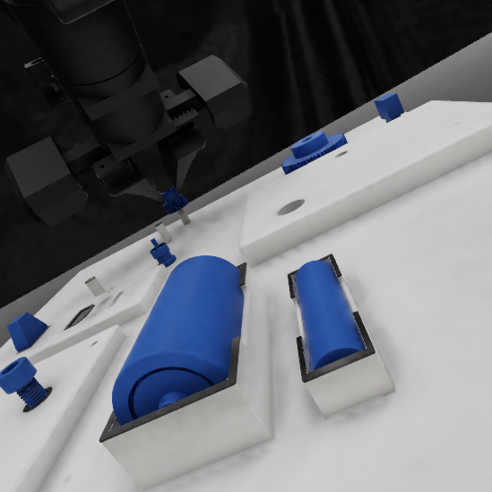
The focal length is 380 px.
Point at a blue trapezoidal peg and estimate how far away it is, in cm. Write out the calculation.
Pixel: (24, 335)
Endpoints: (13, 320), (34, 340)
Apparent size = sqrt((34 - 13)^2 + (340 - 320)^2) = 29 px
True size ≈ 1.8 cm
Depth = focal length * true size / apparent size = 380 * 1.8 / 29 = 23.6 cm
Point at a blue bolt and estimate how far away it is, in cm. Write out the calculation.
Pixel: (35, 392)
Endpoints: (7, 365), (40, 401)
Apparent size = sqrt((40 - 7)^2 + (401 - 365)^2) = 49 px
True size ≈ 2.0 cm
Depth = focal length * true size / apparent size = 380 * 2.0 / 49 = 15.5 cm
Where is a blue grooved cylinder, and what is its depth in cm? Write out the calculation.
Pixel: (166, 255)
Endpoints: (151, 240), (170, 265)
Apparent size = sqrt((170 - 151)^2 + (265 - 240)^2) = 31 px
True size ≈ 2.3 cm
Depth = focal length * true size / apparent size = 380 * 2.3 / 31 = 28.2 cm
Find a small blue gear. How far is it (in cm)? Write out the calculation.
Pixel: (172, 194)
Endpoints: (167, 190), (179, 209)
Apparent size = sqrt((179 - 167)^2 + (209 - 190)^2) = 22 px
True size ≈ 2.2 cm
Depth = focal length * true size / apparent size = 380 * 2.2 / 22 = 38.0 cm
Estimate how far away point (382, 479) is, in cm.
7.3
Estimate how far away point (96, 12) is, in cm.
19.2
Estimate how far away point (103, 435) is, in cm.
9.4
